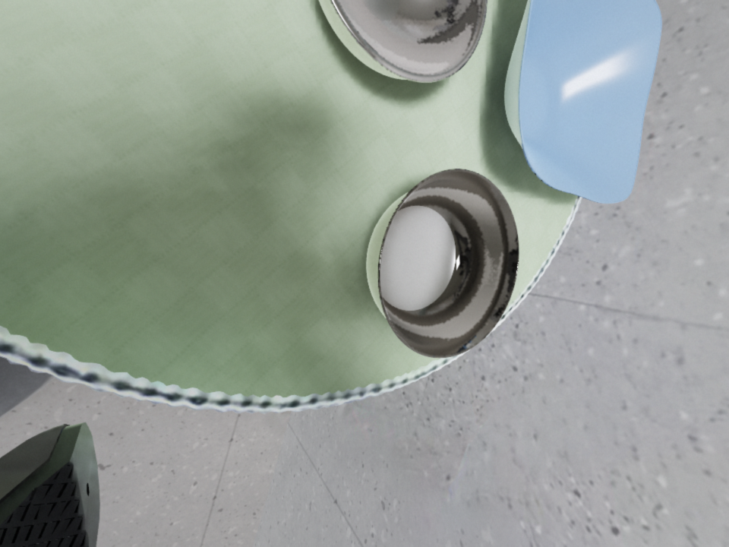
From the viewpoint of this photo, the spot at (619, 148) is 12.4 inches away.
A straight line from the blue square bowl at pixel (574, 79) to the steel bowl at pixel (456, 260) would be 8.8 inches long.
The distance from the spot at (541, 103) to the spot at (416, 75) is 7.6 inches.
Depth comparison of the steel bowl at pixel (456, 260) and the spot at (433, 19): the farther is the steel bowl at pixel (456, 260).
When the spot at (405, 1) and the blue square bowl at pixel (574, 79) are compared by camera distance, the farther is the blue square bowl at pixel (574, 79).
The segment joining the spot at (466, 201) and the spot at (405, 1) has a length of 5.5 inches.
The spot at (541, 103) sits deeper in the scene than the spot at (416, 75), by 4.8 inches.
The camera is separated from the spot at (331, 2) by 6.8 inches.
